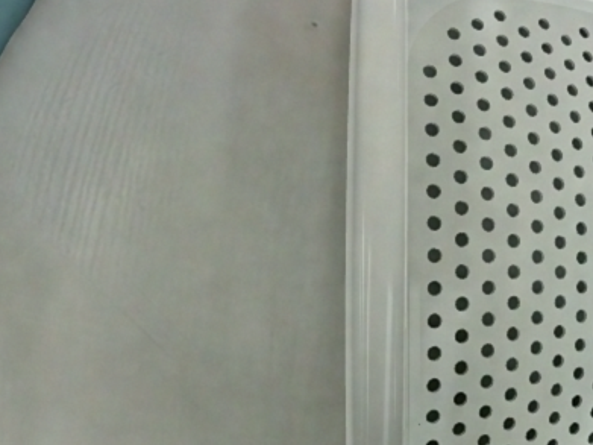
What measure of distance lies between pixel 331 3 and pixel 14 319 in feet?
0.575

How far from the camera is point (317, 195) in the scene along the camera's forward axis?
0.592 ft

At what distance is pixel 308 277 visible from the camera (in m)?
0.178

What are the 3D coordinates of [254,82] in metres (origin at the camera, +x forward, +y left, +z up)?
(0.183, 0.017, 0.053)

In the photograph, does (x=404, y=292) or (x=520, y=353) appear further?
(x=520, y=353)

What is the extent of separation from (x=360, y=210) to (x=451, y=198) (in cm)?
10.1

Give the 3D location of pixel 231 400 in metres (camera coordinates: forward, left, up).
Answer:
(0.173, 0.025, -0.064)

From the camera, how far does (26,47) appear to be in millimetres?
182

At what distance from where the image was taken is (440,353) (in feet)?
0.564

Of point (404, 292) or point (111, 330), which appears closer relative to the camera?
point (404, 292)

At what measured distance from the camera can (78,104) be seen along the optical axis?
180mm

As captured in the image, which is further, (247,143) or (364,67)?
(247,143)

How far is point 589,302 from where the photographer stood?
0.174 meters

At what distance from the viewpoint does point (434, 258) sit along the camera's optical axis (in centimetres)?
18.0

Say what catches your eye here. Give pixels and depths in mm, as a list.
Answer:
- white plastic basket (379, 108): 86 mm

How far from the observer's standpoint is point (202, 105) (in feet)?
0.597

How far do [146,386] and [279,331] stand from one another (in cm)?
5.5

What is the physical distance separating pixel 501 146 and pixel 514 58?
0.040m
